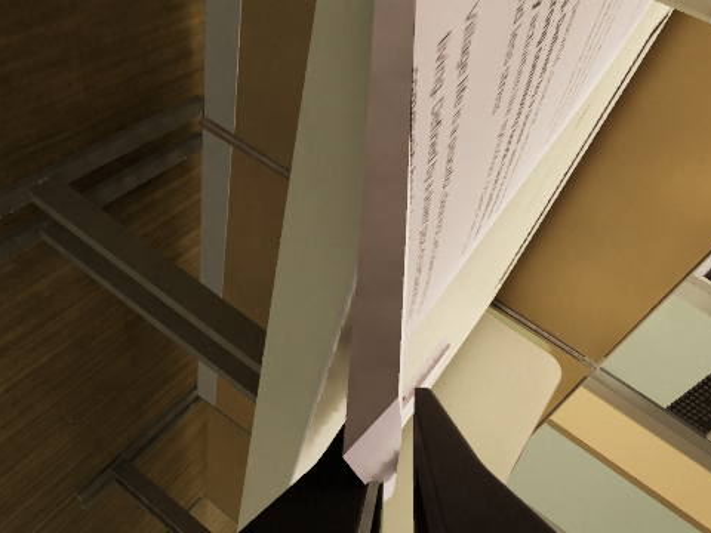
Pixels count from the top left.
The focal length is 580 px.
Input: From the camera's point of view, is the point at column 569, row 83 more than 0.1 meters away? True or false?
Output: true
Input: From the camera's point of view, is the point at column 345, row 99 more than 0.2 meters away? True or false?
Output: false
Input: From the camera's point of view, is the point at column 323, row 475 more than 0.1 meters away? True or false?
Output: false
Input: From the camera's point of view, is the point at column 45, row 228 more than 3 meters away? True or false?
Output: false
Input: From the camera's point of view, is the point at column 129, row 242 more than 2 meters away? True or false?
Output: false
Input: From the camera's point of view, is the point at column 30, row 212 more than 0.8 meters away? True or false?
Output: true
